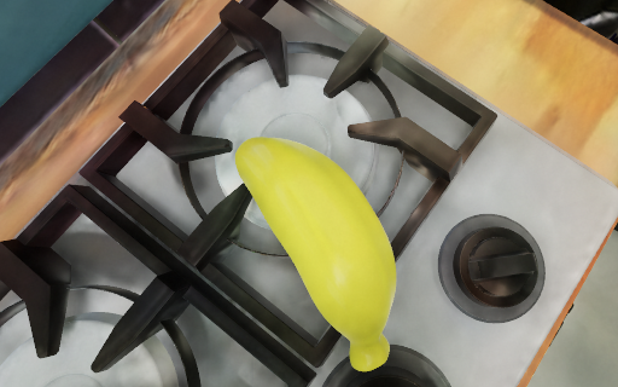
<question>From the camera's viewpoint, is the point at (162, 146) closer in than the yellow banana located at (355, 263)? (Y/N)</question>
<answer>N</answer>
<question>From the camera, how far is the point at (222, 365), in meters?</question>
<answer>0.160</answer>
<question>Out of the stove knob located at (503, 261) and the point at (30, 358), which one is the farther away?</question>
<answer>point at (30, 358)</answer>
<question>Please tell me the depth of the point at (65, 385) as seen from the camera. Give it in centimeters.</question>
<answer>16.4</answer>
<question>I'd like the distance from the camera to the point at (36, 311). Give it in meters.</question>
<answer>0.159</answer>
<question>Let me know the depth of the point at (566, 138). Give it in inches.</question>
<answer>6.6</answer>
